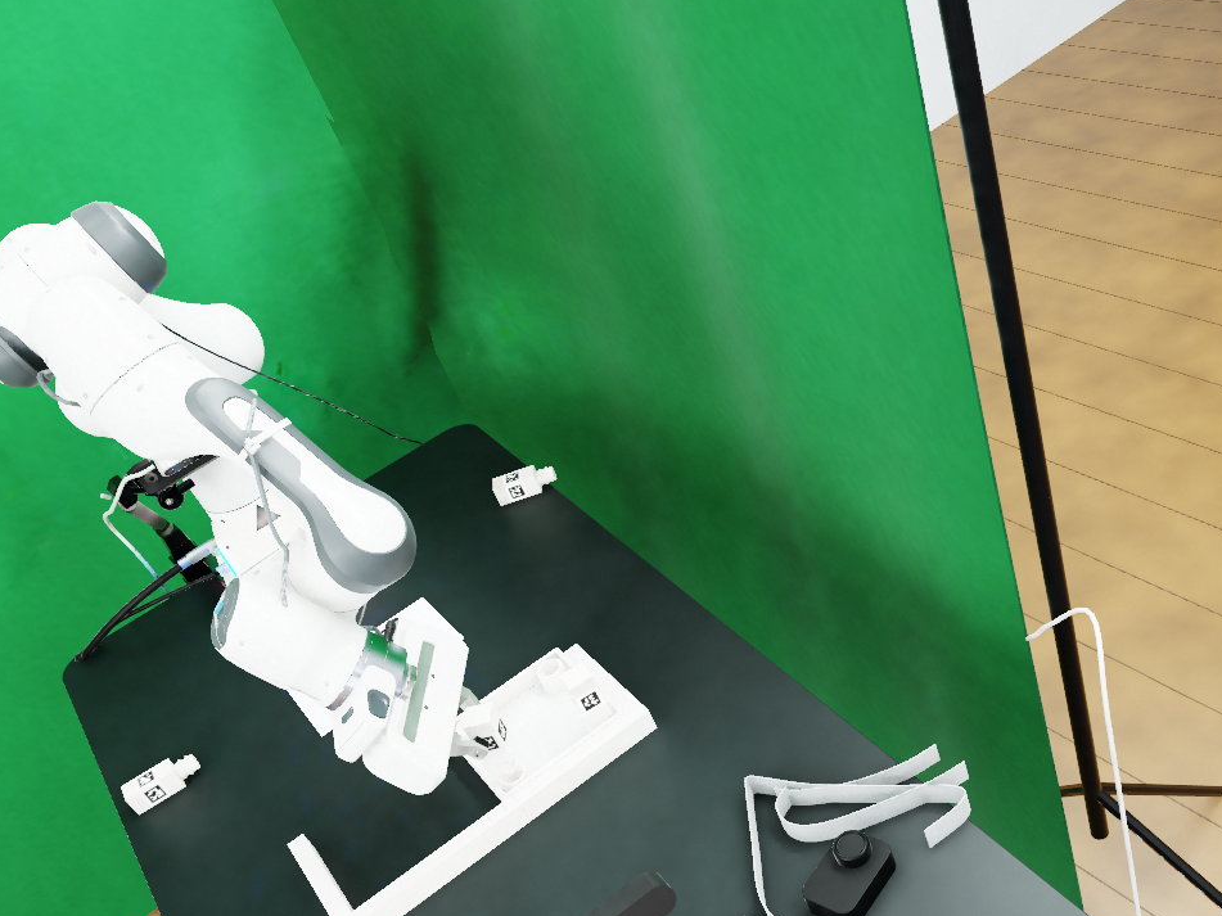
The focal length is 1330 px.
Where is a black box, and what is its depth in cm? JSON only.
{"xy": [839, 899], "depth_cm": 122.7}
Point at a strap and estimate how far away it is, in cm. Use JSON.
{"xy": [893, 797], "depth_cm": 129.7}
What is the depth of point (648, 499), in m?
2.39
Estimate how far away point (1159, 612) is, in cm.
242.5
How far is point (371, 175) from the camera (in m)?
2.18
